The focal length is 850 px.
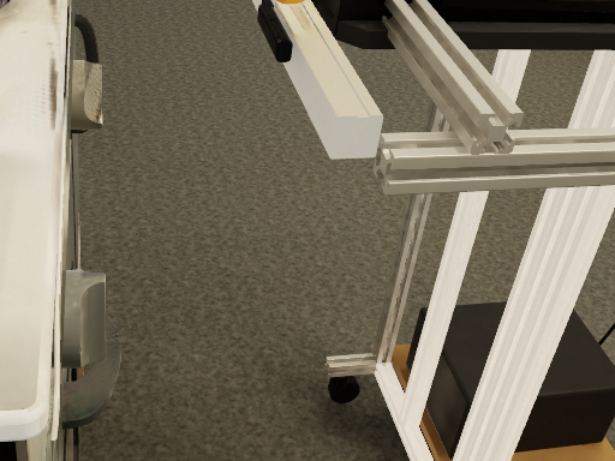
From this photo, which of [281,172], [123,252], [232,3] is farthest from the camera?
[232,3]

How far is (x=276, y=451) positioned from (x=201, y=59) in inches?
44.40

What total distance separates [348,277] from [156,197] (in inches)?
14.68

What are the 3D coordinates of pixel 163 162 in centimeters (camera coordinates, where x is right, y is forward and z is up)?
(-26.6, 158.0, 12.6)

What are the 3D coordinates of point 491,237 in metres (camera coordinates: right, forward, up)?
(0.330, 1.526, -0.012)

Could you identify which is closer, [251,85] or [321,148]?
[321,148]

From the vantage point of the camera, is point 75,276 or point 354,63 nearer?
point 75,276

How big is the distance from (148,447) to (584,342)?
547mm

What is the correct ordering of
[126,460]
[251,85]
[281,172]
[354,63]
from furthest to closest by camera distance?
1. [354,63]
2. [251,85]
3. [281,172]
4. [126,460]

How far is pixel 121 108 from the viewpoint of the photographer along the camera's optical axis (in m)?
1.72

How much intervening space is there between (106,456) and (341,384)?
31.1 cm

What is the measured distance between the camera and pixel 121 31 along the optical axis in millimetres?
2018

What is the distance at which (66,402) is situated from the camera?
41.2cm

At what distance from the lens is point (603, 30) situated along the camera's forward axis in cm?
48.0

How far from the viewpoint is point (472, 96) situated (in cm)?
36.3

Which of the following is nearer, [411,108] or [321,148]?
[321,148]

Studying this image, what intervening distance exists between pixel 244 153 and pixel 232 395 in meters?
0.63

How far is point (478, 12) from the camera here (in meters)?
0.47

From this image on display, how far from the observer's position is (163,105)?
5.765ft

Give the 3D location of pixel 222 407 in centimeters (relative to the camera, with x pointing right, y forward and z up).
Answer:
(-11.1, 111.9, -23.3)

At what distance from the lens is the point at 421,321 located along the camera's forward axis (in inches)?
41.01

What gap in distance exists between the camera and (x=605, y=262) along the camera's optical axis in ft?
4.95

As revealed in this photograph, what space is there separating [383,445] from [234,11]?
1425 millimetres
